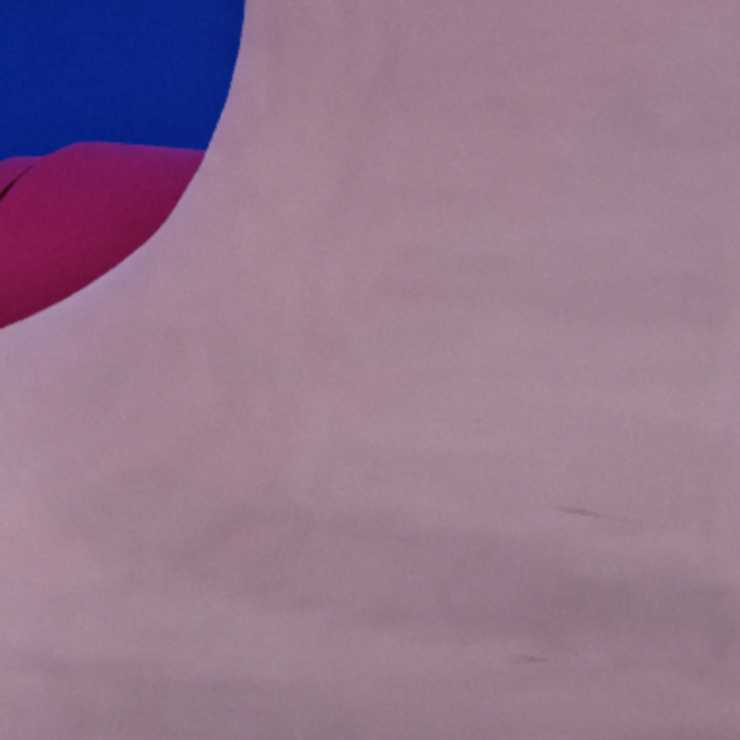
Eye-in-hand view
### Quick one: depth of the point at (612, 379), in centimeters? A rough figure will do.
3 cm

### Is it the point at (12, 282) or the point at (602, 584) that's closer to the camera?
the point at (602, 584)

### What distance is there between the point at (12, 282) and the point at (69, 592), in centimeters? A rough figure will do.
3 cm

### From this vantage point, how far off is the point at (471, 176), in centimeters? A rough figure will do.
4 cm

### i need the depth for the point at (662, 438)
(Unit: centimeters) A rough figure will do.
3 cm

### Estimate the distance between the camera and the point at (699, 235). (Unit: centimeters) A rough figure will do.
3 cm

